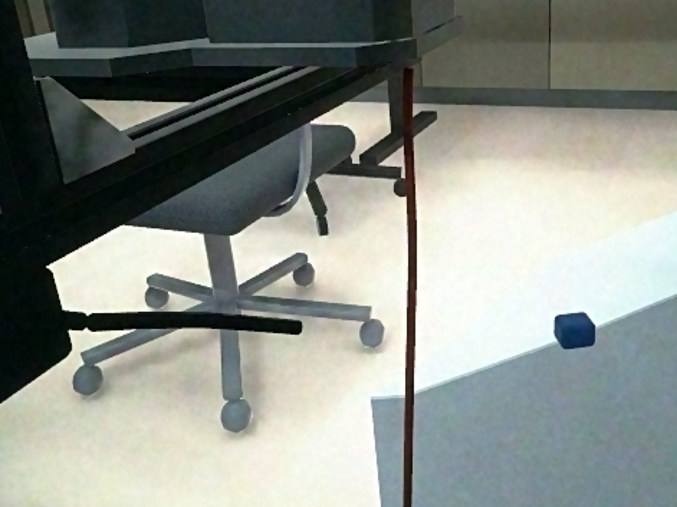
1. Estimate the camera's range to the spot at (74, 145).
I'd estimate 8.1in.
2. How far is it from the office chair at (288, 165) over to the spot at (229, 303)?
Approximately 14.6in.
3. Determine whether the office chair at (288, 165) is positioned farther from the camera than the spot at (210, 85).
Yes
